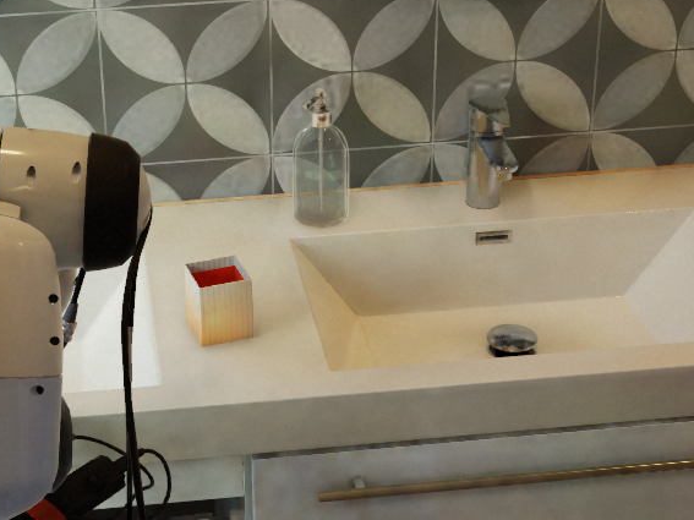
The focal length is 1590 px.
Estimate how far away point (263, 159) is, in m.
2.182
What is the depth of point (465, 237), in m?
2.127
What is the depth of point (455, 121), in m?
2.187
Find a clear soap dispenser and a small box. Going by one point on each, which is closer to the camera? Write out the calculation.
Clear soap dispenser: pixel (322, 151), depth ≈ 206.8 cm
Small box: pixel (222, 310), depth ≈ 184.6 cm
Depths: 184.6 < 206.8
Closer to the camera: small box
